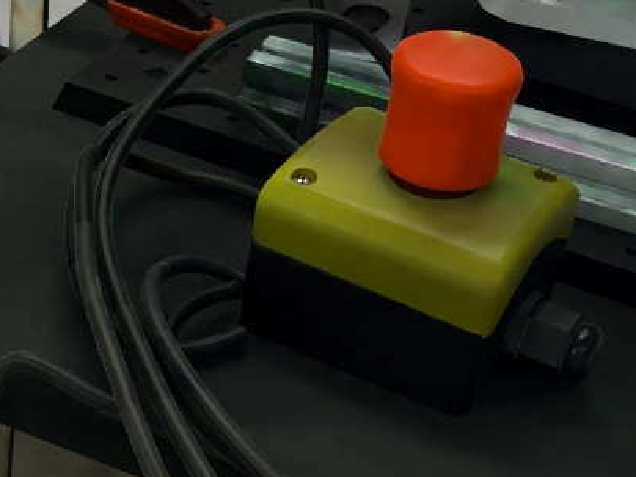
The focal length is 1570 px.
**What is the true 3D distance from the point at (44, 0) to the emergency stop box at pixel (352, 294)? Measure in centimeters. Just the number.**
24.5

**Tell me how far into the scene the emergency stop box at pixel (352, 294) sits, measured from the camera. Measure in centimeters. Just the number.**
47.2

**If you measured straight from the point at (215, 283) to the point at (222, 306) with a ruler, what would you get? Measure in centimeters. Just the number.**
1.3

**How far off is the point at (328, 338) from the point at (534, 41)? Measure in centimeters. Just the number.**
16.0

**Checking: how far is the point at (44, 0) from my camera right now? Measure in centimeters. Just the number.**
65.1

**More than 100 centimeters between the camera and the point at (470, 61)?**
no

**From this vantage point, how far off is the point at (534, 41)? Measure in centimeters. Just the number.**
58.0

